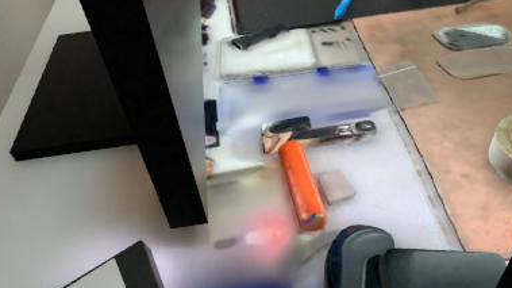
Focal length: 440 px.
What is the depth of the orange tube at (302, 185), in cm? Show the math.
Physical size: about 1.7 cm
Edges: (289, 190), (314, 181)
Size in the image = sqrt((314 - 289)^2 + (190 - 181)^2) = 27 px
Depth = focal length * physical size / size in the image = 440 * 1.7 / 27 = 27.7 cm
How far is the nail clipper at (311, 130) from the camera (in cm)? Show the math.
Physical size: about 8.3 cm
Edges: (262, 138), (373, 122)
Size in the image = sqrt((373 - 262)^2 + (138 - 122)^2) = 112 px
Depth = focal length * physical size / size in the image = 440 * 8.3 / 112 = 32.6 cm
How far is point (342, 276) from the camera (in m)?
0.221
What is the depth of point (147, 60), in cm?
17.9
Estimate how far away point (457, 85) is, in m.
0.355
